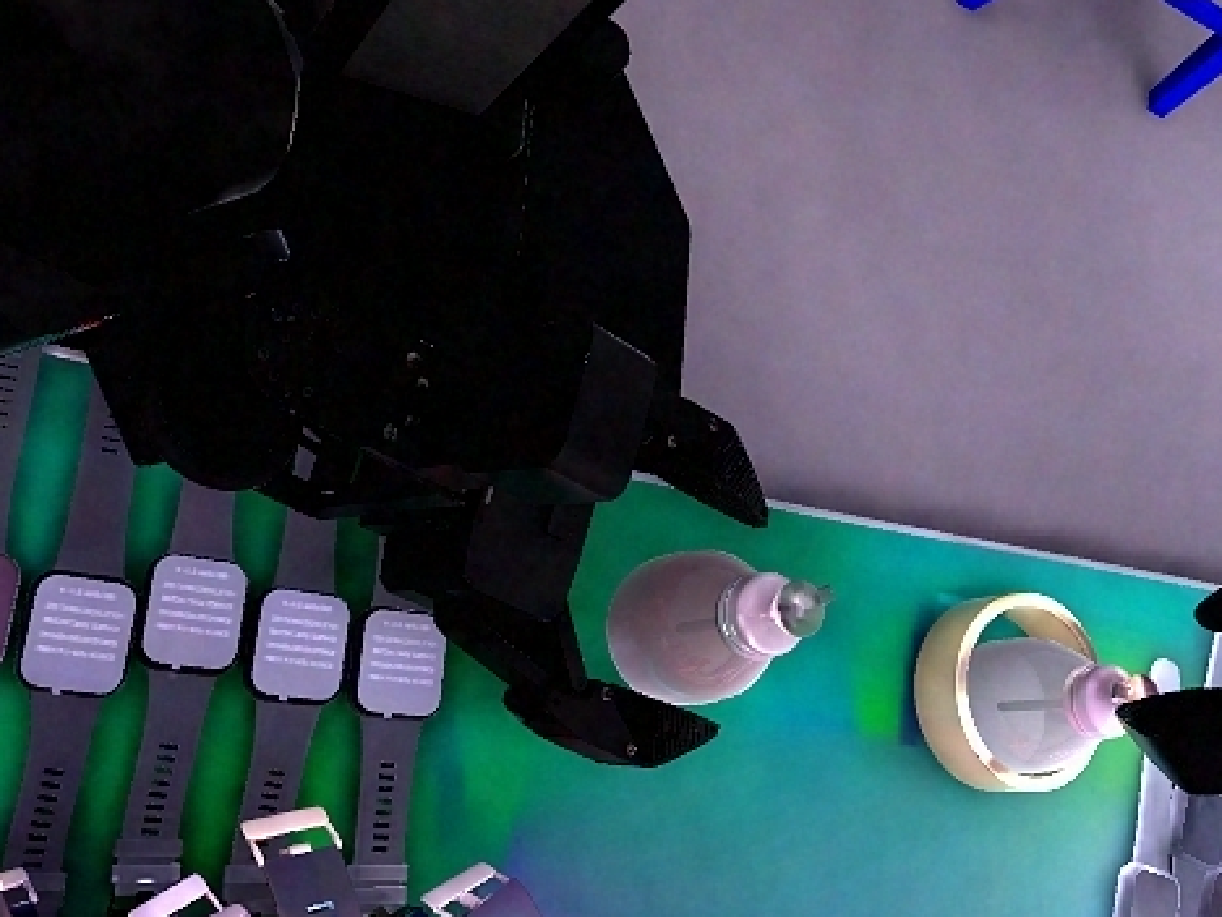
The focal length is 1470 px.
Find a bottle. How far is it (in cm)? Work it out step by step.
Pixel: (664, 596)
Edges: (674, 554), (696, 704)
Apparent span = √((696 - 674)² + (704 - 554)²) = 152 px
Actual span ≈ 6.5 cm
Depth = focal length · actual span / apparent span = 1470 · 6.5 / 152 = 62.9 cm
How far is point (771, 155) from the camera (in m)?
1.689
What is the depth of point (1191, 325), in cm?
199.4
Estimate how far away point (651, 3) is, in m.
1.645
